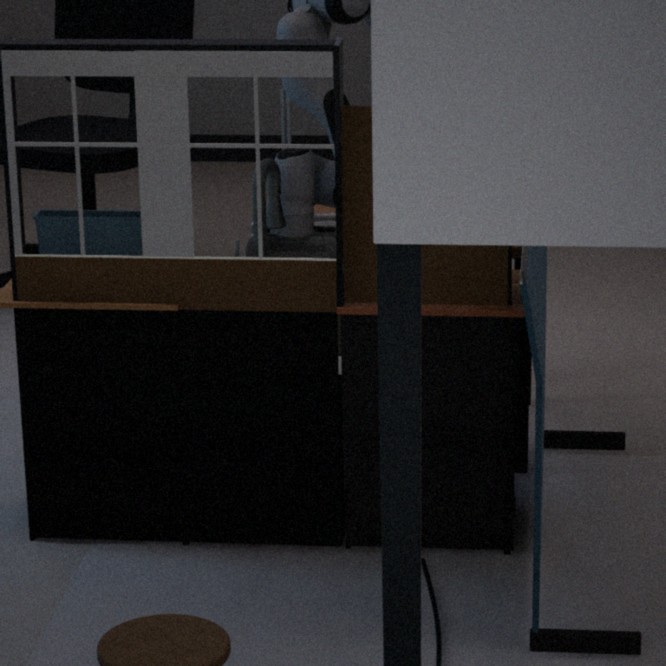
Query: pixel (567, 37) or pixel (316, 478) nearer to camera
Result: pixel (567, 37)
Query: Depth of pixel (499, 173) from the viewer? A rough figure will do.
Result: 2.8 metres
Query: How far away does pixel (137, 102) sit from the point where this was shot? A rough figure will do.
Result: 3.9 metres
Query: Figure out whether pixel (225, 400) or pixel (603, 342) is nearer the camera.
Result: pixel (225, 400)
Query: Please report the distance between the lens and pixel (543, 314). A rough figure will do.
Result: 3.9 metres
